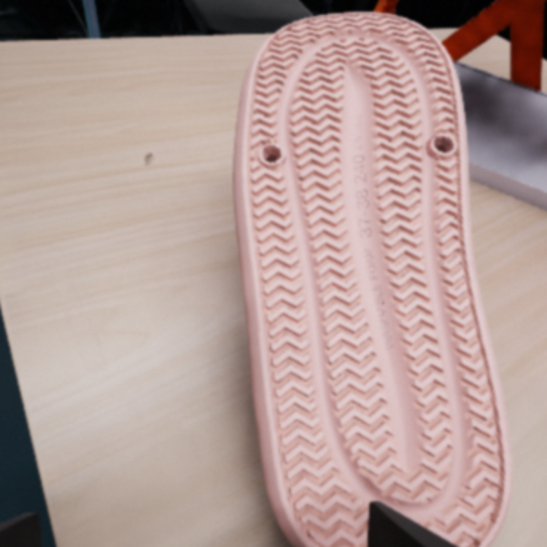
Right or left: which way to slide the gripper toward the shoe rack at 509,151?

Right

What's the lateral misalignment of pixel 478,337 relative to the jaws (millimetres)?

95 mm to the right

Tell me how much farther the gripper must advance to line up with the shoe rack. Answer in millimetres.

264 mm

